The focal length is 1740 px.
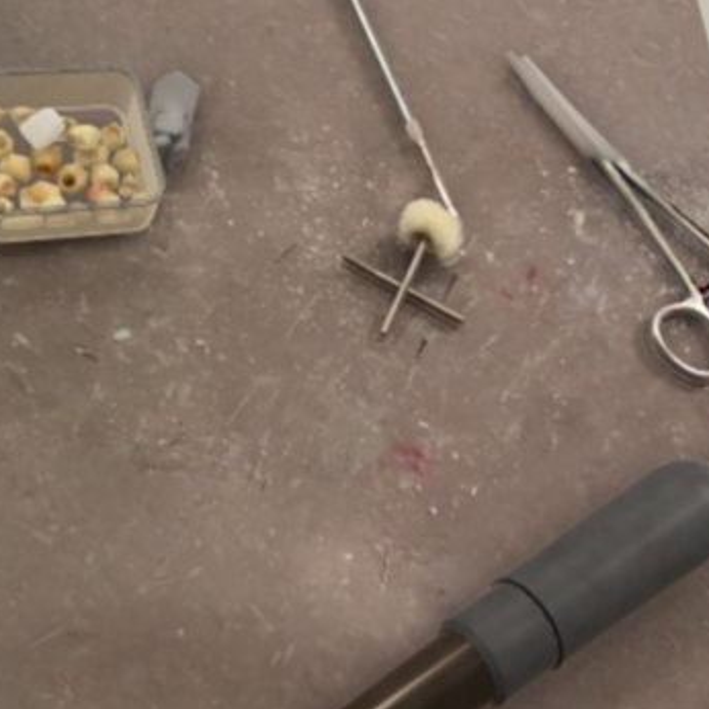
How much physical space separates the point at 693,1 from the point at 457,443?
0.204 m

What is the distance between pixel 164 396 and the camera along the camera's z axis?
47.2cm

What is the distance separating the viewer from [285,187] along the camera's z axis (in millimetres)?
515

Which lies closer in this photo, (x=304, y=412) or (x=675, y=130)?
(x=304, y=412)

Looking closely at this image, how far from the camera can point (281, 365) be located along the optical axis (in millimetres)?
486

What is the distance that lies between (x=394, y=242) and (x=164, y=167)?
0.235 ft

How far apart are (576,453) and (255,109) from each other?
142mm

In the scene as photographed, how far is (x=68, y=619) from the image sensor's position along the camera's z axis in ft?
1.433

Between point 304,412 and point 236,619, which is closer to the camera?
point 236,619

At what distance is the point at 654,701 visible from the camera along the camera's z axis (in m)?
0.466

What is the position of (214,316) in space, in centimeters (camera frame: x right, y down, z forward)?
(-3.9, -1.1, 48.8)

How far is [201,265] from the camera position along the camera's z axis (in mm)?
495

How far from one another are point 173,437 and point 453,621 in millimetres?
90

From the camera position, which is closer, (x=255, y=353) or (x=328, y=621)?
(x=328, y=621)

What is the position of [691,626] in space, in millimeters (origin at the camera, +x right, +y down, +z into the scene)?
(92, 74, 480)

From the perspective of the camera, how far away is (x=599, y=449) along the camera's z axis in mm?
499

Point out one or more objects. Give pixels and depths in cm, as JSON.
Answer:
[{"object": "gray rotary handpiece", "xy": [611, 552], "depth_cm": 45.1}, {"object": "cream felt polishing bur", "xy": [441, 230], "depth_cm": 49.9}, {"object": "steel hemostat forceps", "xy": [562, 111], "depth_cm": 55.0}, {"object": "steel dental instrument", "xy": [378, 54], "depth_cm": 54.2}]

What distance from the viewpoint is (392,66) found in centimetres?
54.8
